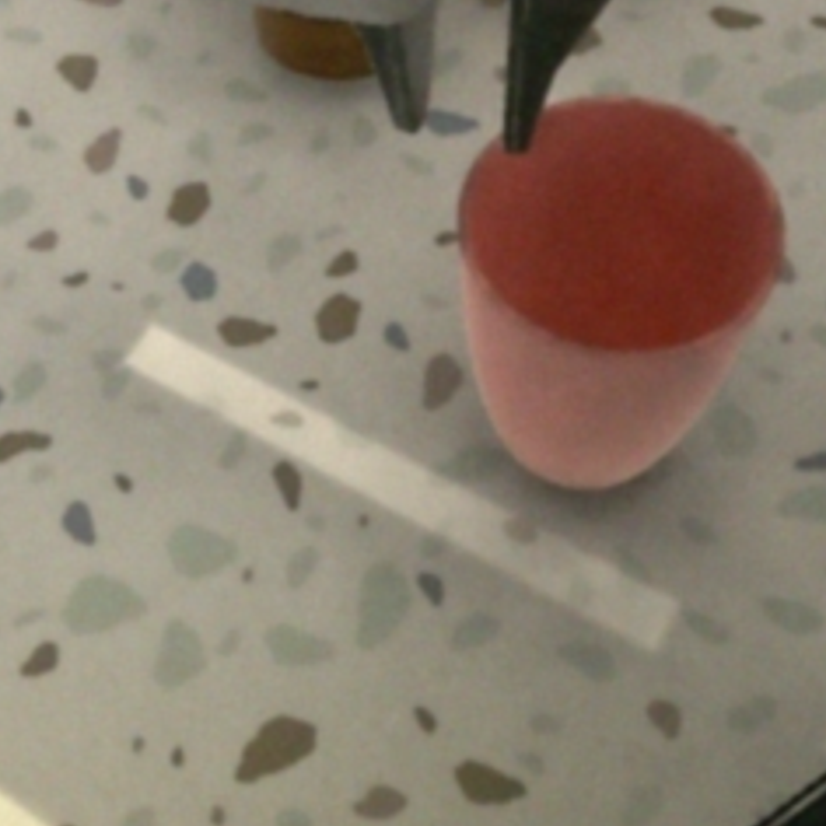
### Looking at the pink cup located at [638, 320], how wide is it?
Something like 8 cm.

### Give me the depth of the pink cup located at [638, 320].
It's about 41 cm away.

